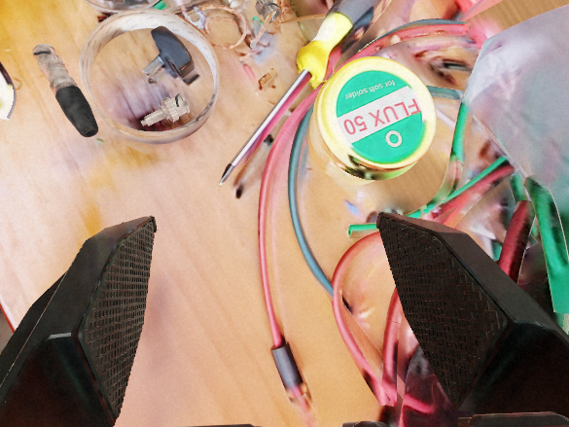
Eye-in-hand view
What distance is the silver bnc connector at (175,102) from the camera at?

20.6 centimetres

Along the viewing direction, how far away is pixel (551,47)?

23.0 centimetres

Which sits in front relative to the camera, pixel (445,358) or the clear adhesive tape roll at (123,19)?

pixel (445,358)

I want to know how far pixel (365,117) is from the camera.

20.7 centimetres

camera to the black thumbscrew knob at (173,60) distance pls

21.2 centimetres

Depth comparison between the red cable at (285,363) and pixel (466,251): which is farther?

the red cable at (285,363)

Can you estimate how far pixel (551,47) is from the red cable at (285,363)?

25.3 centimetres

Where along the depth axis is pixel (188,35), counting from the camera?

22.1 centimetres

